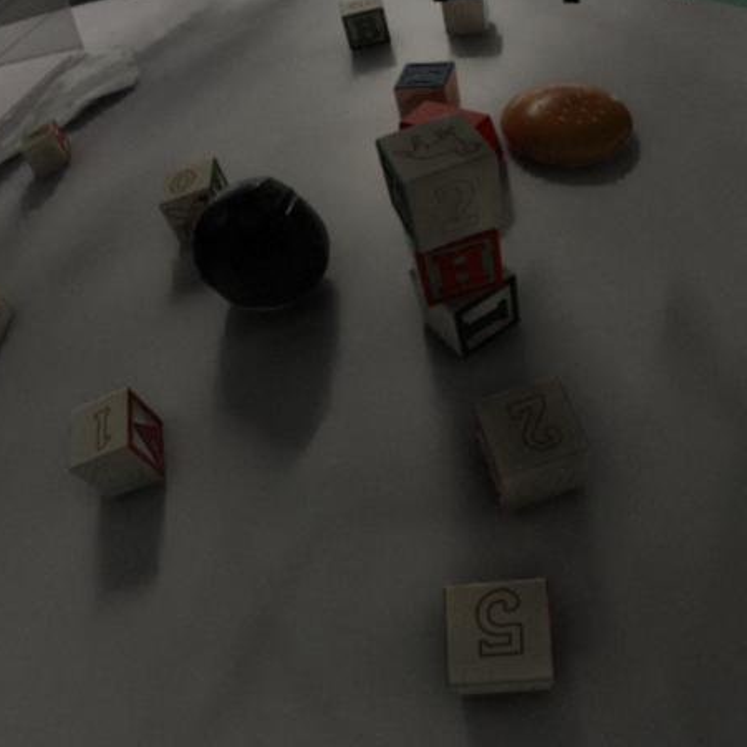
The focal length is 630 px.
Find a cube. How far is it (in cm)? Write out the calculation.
Location: (515, 433)
Opposite edges: (514, 389), (551, 495)
Size in the image = √((551 - 514)² + (495 - 389)²) = 112 px
Real size ≈ 3.9 cm
Depth = focal length · real size / size in the image = 630 · 3.9 / 112 = 21.9 cm
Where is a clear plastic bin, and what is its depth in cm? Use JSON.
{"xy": [32, 25], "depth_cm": 43.4}
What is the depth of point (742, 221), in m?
0.271
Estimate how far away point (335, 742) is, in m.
0.191
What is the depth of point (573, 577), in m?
0.207
